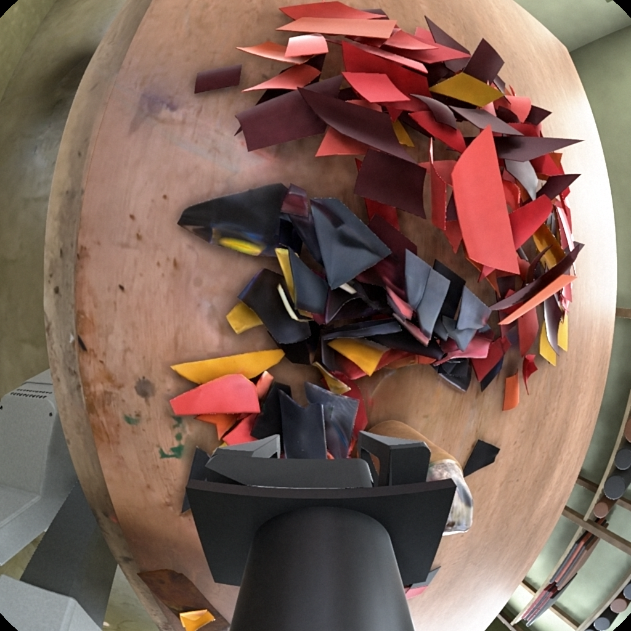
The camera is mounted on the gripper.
What depth does the camera see the tapered salmon scrap near 233,400 at, in cm? Return JSON.
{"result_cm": 21.7}

distance camera the long yellow scrap near 252,365
In cm, please. Return JSON.
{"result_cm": 22.4}

How far off is the long black scrap near 304,432 from whoever took this picture, in cm? Return JSON.
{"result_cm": 22.4}

From this vantage point, how far off is the dark slate-blue scrap near 344,250, in cm? Return JSON.
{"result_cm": 20.9}

What depth does the camera see point 255,154 at, in cm? Return JSON.
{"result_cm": 21.1}

